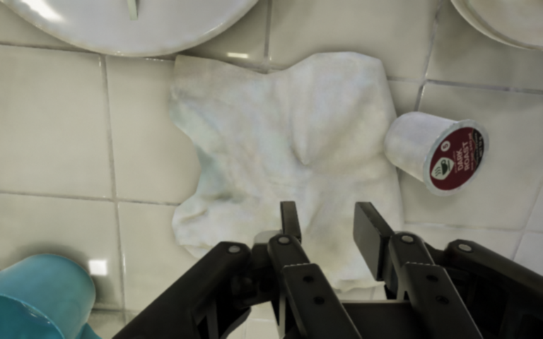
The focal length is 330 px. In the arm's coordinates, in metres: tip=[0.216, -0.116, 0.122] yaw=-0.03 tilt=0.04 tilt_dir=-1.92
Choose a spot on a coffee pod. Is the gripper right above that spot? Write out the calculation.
Coffee pod: pixel (428, 140)
Spot straight below the gripper: (308, 171)
Gap right in the picture ≈ 0.066 m
Gap up in the picture ≈ 0.032 m
Picture right, in the arm's axes = (cos(yaw), sin(yaw)) = (cos(-0.03), sin(-0.03)) = (1.000, -0.030)
Picture up, in the arm's axes = (-sin(yaw), cos(yaw)) = (0.030, 1.000)
Move = gap right × picture right + gap up × picture up = 0.066 × (1.000, -0.030) + 0.032 × (0.030, 1.000) = (0.067, 0.030) m
Goal = tip + move = (0.216, -0.116) + (0.067, 0.030) = (0.283, -0.086) m
Length of the move = √(0.067² + 0.030²) = 0.073 m
Lined up (within 0.02 m)? 0.073 ≥ 0.02, so no
